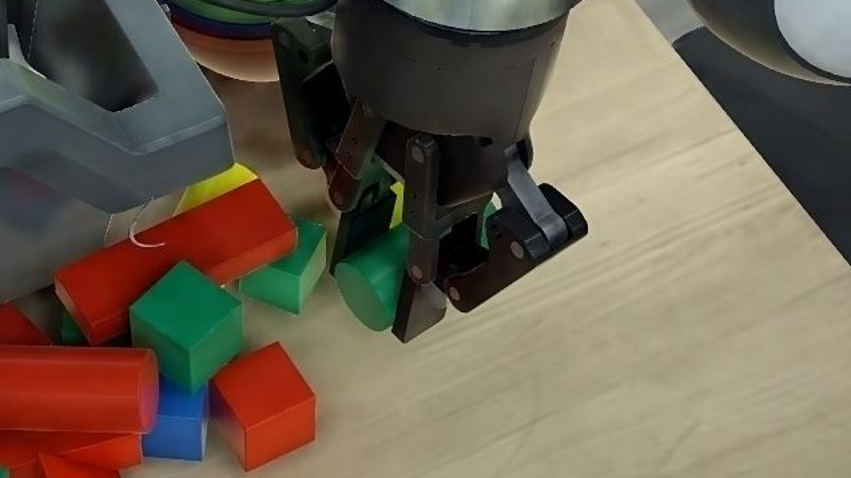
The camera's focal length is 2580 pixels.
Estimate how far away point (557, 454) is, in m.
0.96
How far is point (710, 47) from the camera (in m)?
1.23
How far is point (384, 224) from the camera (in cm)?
95.0
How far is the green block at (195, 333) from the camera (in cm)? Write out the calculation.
Actual size ≈ 4.1 cm
Edges: (150, 288), (225, 363)
Size in pixels = √((225 − 150)² + (363 − 288)²) = 106 px
Distance from the camera = focal length × actual size / size in pixels = 2580 × 4.1 / 106 = 99.8 cm
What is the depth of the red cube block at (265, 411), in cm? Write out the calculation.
Actual size ≈ 4.0 cm
Edges: (239, 359), (286, 453)
Size in pixels = √((286 − 239)² + (453 − 359)²) = 105 px
Distance from the camera = focal length × actual size / size in pixels = 2580 × 4.0 / 105 = 98.3 cm
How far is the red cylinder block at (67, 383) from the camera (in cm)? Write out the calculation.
Actual size ≈ 3.0 cm
Edges: (66, 431), (68, 347)
Size in pixels = √((68 − 66)² + (431 − 347)²) = 84 px
Distance from the camera = focal length × actual size / size in pixels = 2580 × 3.0 / 84 = 92.1 cm
